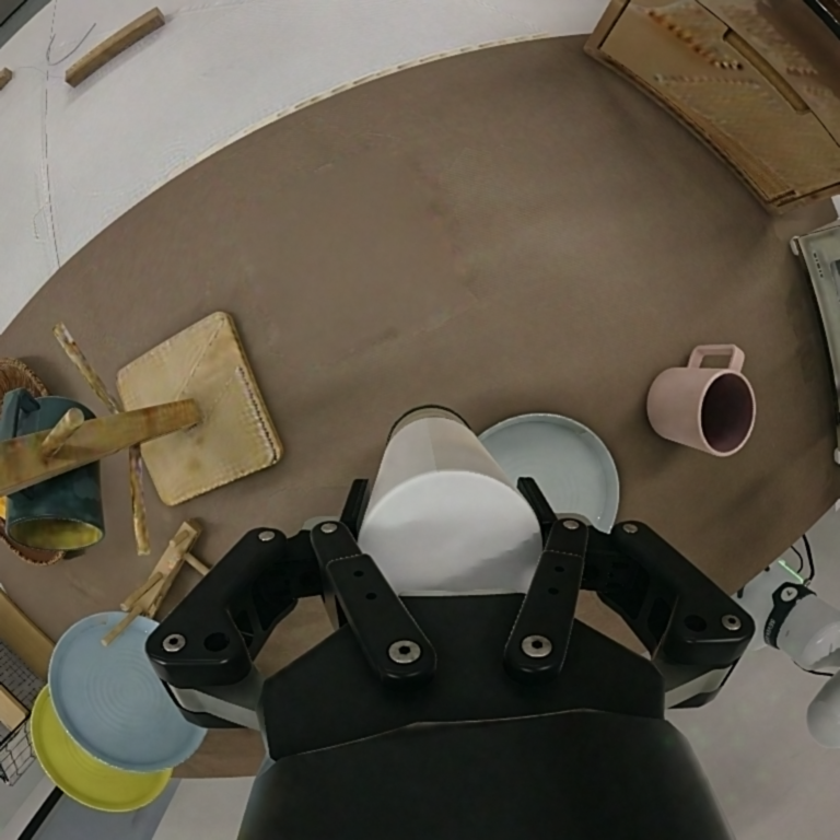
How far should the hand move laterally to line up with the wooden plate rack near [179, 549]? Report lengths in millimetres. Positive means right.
-269
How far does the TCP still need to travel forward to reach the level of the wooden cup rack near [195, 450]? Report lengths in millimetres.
200
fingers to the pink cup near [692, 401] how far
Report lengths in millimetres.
274
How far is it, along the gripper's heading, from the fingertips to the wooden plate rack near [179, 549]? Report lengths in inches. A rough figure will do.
7
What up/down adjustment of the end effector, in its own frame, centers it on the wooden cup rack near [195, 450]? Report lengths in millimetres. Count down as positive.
57
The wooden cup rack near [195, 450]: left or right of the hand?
left
